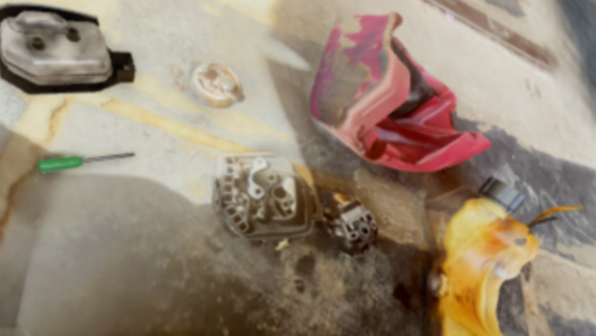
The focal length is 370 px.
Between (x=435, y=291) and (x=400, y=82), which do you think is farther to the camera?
(x=435, y=291)

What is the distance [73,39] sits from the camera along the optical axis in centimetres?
35.0

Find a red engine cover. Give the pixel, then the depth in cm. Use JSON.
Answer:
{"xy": [412, 116], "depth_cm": 56.1}

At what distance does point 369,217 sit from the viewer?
1.467 feet

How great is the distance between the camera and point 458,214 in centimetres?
47.2

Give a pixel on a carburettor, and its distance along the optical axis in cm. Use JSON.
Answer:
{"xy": [353, 234], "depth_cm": 42.7}

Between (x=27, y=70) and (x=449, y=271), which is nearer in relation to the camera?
(x=27, y=70)

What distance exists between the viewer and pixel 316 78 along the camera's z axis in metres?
0.543

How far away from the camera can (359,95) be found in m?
0.431

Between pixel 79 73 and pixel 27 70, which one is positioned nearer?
pixel 27 70

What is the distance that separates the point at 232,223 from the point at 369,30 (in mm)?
315

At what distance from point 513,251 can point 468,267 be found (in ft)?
0.190

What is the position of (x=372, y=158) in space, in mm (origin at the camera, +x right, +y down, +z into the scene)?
(89, -9, 449)

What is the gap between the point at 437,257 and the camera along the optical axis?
50.4 cm

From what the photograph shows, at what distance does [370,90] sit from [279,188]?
148mm

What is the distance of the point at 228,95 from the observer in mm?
444

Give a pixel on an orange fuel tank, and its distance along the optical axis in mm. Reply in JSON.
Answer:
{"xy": [462, 217], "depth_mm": 470}

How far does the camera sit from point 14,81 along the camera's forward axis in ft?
1.142

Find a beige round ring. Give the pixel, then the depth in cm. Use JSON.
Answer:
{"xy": [211, 84], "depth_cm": 43.8}

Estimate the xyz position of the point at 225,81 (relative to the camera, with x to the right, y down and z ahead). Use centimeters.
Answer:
(-8.7, -10.2, 45.0)

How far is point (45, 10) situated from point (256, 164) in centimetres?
24.7

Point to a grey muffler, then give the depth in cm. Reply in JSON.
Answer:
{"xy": [11, 33], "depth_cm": 32.7}
